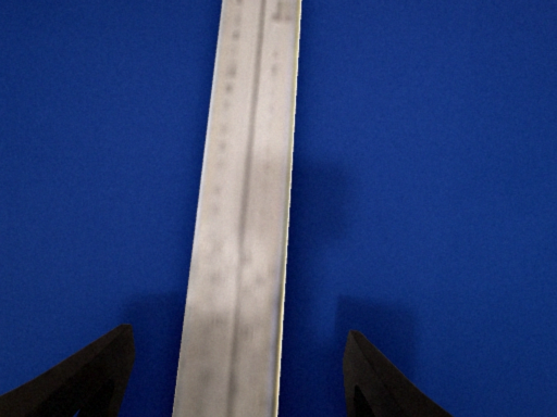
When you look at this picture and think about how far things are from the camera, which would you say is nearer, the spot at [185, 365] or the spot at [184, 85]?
Of the spot at [185, 365] and the spot at [184, 85], the lower depth value goes to the spot at [185, 365].
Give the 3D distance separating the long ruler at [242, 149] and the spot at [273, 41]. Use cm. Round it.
The segment joining the long ruler at [242, 149] and the spot at [273, 41] has a length of 5 centimetres.
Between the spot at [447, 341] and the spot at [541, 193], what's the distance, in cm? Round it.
As the crow flies, the spot at [447, 341] to the spot at [541, 193] is 8 centimetres.
